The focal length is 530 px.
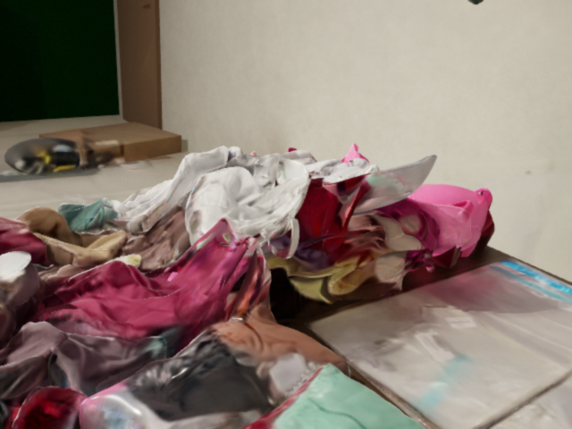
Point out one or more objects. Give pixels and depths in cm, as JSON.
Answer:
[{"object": "tan undergarment", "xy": [91, 254], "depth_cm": 55.2}]

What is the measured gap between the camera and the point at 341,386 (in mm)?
432

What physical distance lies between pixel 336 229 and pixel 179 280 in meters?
0.194

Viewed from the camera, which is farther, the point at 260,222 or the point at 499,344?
the point at 499,344

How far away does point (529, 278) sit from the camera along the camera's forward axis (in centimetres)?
75.5

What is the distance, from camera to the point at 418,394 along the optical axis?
0.502 m

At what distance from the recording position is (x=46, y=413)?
41.7 centimetres

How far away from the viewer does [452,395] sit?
1.650 feet

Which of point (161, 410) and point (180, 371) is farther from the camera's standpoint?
point (180, 371)

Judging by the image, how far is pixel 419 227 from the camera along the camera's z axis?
65.3 cm

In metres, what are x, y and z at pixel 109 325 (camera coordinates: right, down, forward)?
(-0.162, 0.102, 0.482)

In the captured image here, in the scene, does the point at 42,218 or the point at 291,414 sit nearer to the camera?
the point at 291,414

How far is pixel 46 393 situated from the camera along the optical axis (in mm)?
423

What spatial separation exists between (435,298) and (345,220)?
175 millimetres

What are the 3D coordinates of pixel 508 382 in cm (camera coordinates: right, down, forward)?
(22.3, 16.8, 52.7)

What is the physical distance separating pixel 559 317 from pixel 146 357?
503 millimetres

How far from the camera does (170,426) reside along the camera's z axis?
386 millimetres

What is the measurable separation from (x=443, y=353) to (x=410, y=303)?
0.104m
